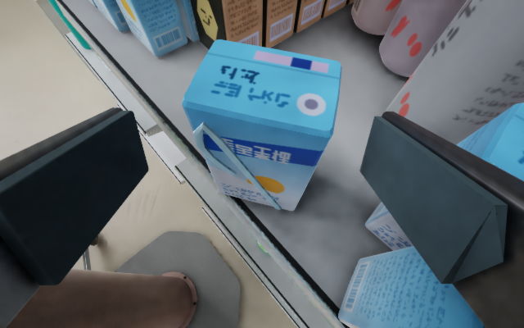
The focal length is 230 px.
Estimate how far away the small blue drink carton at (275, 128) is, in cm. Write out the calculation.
Actual size ≈ 4.9 cm
Edge pixels: (185, 111), (329, 139)
Apparent size = √((329 − 185)² + (139 − 111)²) = 147 px
Distance = focal length × actual size ÷ apparent size = 230 × 4.9 ÷ 147 = 7.7 cm
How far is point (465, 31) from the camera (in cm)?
10.4
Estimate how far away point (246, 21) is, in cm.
17.9
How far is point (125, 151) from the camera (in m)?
0.066
